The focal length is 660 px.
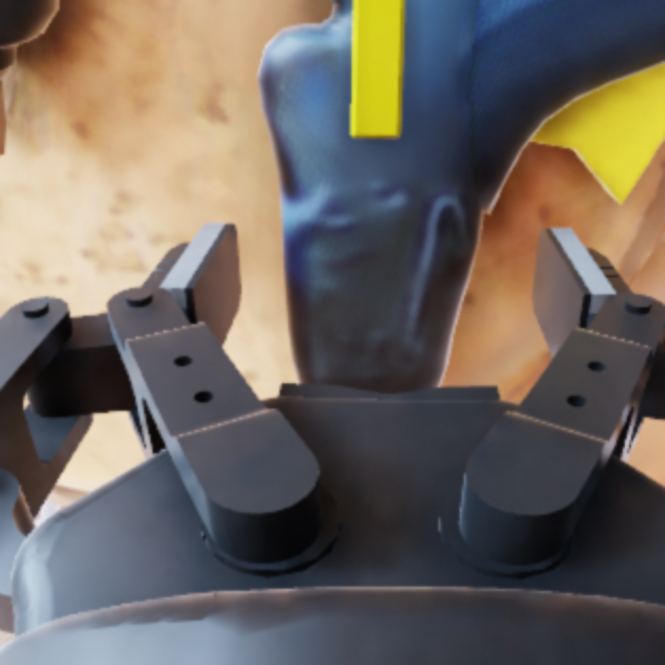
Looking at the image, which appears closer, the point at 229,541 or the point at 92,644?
the point at 92,644

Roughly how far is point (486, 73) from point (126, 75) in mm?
92

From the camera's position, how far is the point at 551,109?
0.13 metres

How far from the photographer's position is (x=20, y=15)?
0.12 metres

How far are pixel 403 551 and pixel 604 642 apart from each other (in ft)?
0.13

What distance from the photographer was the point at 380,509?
72 mm

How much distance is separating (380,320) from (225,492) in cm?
9.1

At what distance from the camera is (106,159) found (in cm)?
16.6

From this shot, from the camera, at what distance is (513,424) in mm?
71

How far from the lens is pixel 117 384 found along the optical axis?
114mm

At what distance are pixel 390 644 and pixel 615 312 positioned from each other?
0.09 meters

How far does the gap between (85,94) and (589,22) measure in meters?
0.12

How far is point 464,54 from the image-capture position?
0.12m

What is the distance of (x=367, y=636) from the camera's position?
0.096 ft

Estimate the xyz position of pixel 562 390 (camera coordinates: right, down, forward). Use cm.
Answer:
(2.9, 0.8, 8.0)

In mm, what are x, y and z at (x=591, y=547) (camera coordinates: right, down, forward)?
(27, 24, 65)

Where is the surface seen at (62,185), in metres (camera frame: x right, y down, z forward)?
(-0.076, -0.038, 0.170)

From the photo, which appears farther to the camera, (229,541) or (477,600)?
(229,541)

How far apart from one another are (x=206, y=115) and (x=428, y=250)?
67 mm

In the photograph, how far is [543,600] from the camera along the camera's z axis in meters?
0.03
